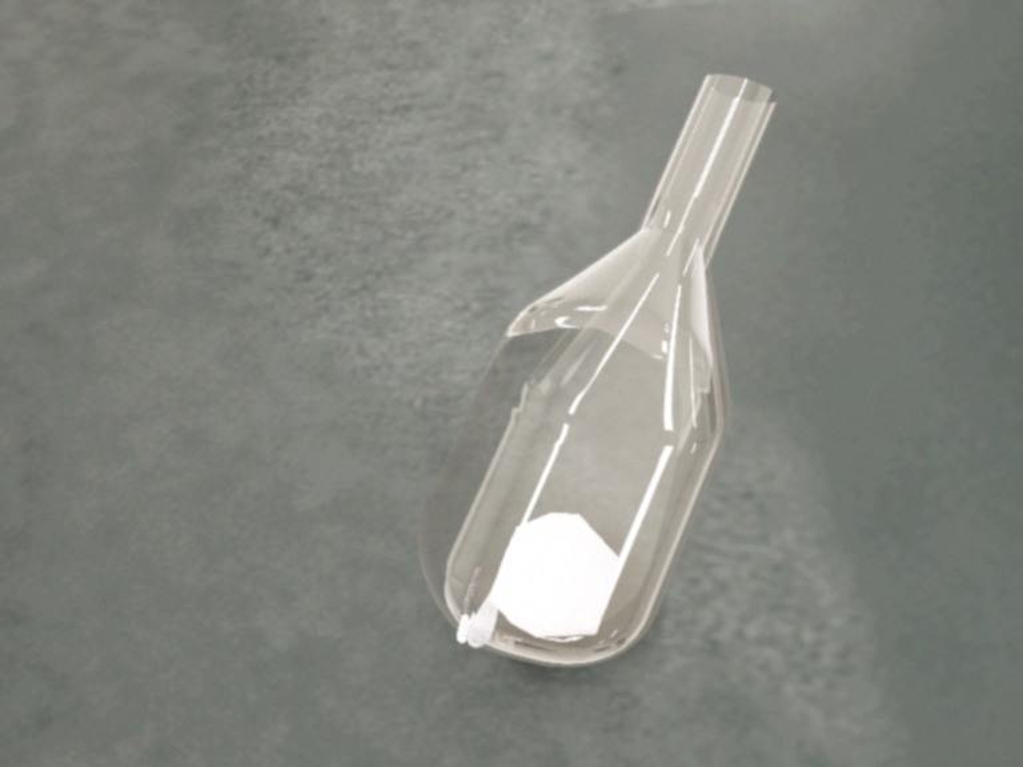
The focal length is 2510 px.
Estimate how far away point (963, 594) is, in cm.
36.2
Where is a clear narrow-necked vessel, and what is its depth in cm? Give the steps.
Location: (540, 480)
Edges: (508, 322), (731, 411)
Size in pixels = sqrt((731 - 508)^2 + (411 - 322)^2) = 240 px
Real size ≈ 3.5 cm
Distance from the camera = focal length * real size / size in pixels = 2510 * 3.5 / 240 = 36.6 cm
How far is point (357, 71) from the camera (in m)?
0.444
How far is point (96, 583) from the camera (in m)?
0.390
